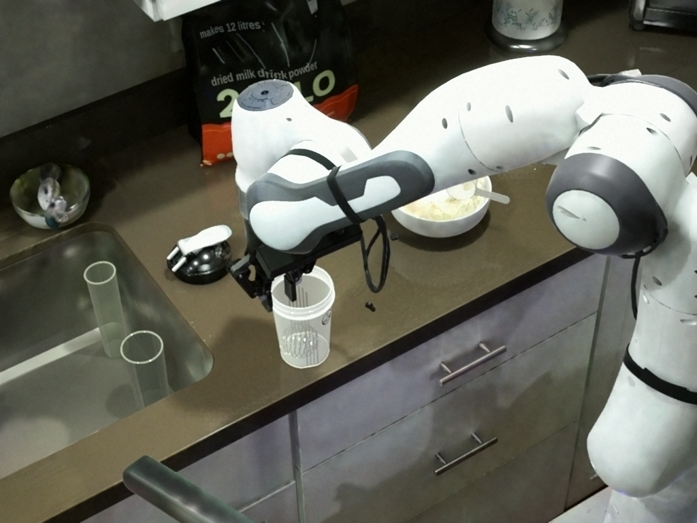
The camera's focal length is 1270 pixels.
From the look of it, pixel (x=383, y=434) is 2.01 metres from the camera.
The distance between the lens and the black shaker lid @ (x=206, y=255) is 1.94 metres.
The distance between the lens and the drawer @ (x=522, y=413) is 2.23 metres.
Behind pixel (x=396, y=192), at a greater camera distance, sits pixel (x=463, y=55), by 1.02 metres.
Between pixel (x=380, y=211) and pixel (x=536, y=10), the greater distance from the camera belongs to pixel (x=536, y=10).
The distance of the black shaker lid @ (x=206, y=255) from the drinking glass @ (x=147, y=392) is about 0.25 metres.
The distance between the camera and the drinking glass @ (x=147, y=392) comes out to 2.01 metres.
The image puts pixel (x=113, y=237) at a depth of 2.06 metres.
